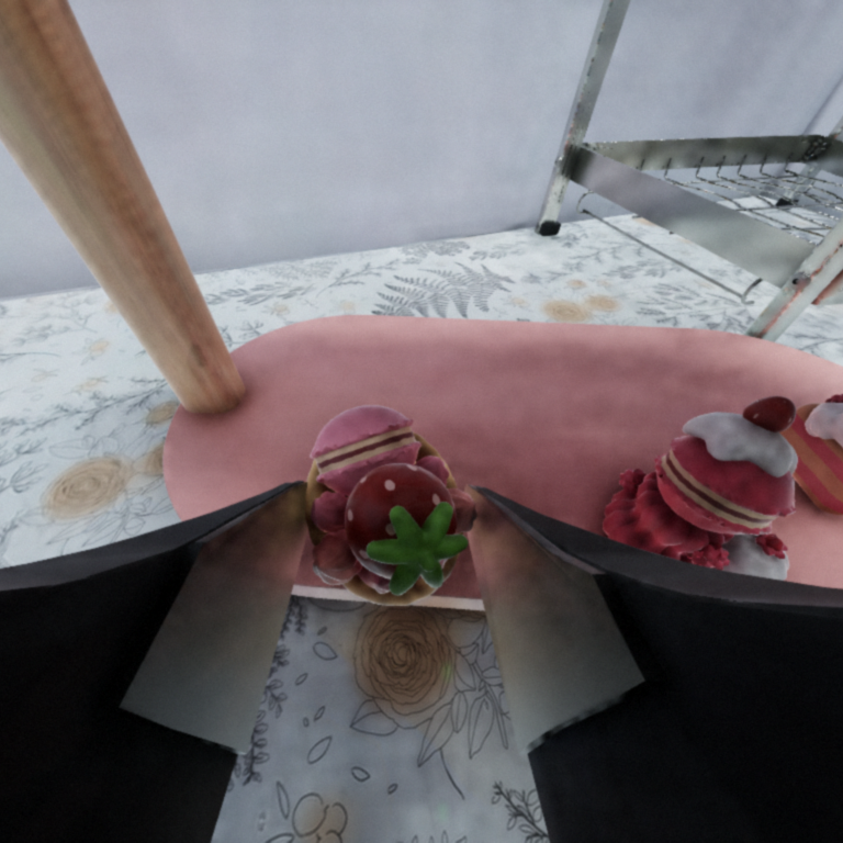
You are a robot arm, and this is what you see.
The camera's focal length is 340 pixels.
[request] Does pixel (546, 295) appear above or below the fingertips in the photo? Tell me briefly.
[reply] Pixel (546, 295) appears above the fingertips in the photo.
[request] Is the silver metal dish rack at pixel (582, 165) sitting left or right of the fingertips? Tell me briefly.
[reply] My answer: right.
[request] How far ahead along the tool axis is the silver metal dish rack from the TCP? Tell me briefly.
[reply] 0.376 m forward.
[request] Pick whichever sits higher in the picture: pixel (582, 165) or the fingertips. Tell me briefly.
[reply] In the picture, pixel (582, 165) appears higher than the fingertips.
